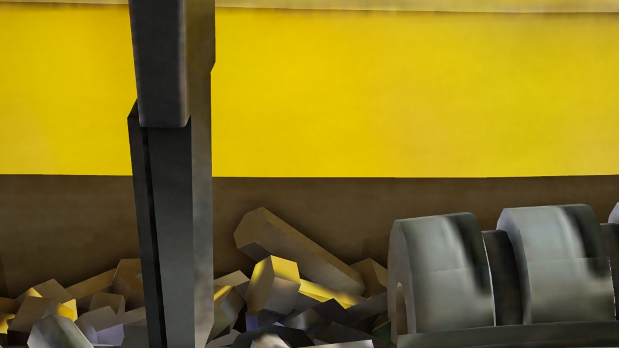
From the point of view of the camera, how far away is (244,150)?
48.8 cm

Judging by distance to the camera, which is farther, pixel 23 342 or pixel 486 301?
pixel 23 342

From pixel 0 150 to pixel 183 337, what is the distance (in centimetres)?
10.5

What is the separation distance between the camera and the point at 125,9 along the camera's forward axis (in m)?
0.459

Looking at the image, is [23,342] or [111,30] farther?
[23,342]

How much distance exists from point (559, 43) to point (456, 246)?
45 millimetres

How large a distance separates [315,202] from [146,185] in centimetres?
17.7

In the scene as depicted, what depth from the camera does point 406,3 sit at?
18.56 inches

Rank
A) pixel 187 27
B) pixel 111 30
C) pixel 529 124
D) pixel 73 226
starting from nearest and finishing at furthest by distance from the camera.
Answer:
pixel 187 27 → pixel 111 30 → pixel 529 124 → pixel 73 226

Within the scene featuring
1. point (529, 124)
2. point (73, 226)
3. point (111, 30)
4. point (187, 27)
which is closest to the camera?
point (187, 27)

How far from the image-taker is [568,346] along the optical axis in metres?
0.448

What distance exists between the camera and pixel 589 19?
481 mm

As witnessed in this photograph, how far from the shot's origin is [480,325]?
1.534 ft

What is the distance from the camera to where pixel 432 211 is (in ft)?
1.809

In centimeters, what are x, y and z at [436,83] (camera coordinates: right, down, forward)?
(2.4, -1.7, 48.5)

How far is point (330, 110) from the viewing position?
0.485m

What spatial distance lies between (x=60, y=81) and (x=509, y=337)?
0.315 ft

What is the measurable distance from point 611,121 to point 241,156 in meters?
0.074

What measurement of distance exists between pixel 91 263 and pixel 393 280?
0.269 feet

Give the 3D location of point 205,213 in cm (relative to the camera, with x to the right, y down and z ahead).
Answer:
(-1.6, 0.6, 38.5)

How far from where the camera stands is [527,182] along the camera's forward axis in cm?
55.3

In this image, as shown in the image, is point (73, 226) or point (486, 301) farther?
point (73, 226)

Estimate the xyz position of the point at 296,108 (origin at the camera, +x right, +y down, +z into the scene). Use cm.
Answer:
(-0.3, -1.2, 48.3)
